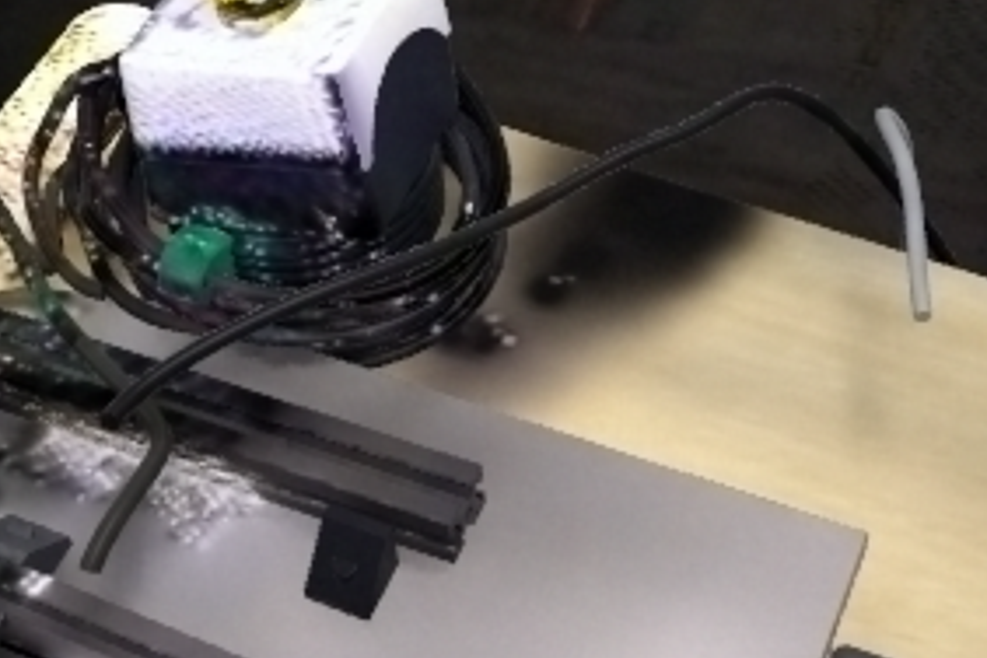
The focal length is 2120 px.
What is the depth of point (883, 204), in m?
1.776
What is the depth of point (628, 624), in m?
0.591
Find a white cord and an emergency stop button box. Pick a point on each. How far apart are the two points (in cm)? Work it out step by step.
White cord: pixel (887, 124), depth ≈ 63.6 cm
Emergency stop button box: pixel (285, 92), depth ≈ 61.1 cm
Gap across the image ≈ 17.8 cm
Depth gap = 63.6 − 61.1 = 2.5 cm
Distance = √(gap across the image² + depth gap²) = √(17.8² + 2.5²) = 18.0 cm
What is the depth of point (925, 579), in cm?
60.7
